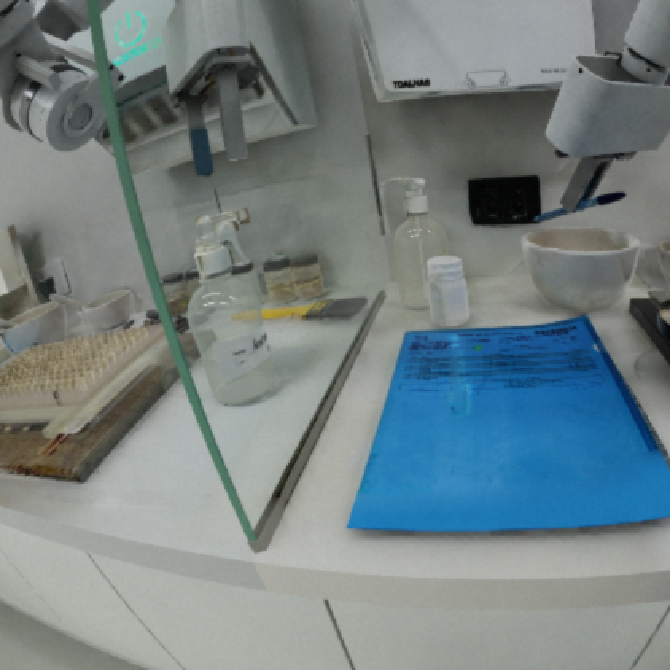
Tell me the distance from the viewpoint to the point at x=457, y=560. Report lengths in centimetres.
The camera is 25 cm from the point at x=457, y=560.
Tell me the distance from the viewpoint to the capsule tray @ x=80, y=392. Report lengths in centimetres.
The camera is 45 cm from the capsule tray @ x=80, y=392.
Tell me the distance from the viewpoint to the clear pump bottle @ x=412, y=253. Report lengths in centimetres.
The camera is 62 cm from the clear pump bottle @ x=412, y=253.
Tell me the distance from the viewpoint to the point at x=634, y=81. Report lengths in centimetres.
The camera is 29 cm from the point at x=634, y=81.
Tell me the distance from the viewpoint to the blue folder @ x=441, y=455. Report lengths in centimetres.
The camera is 33 cm from the blue folder @ x=441, y=455.
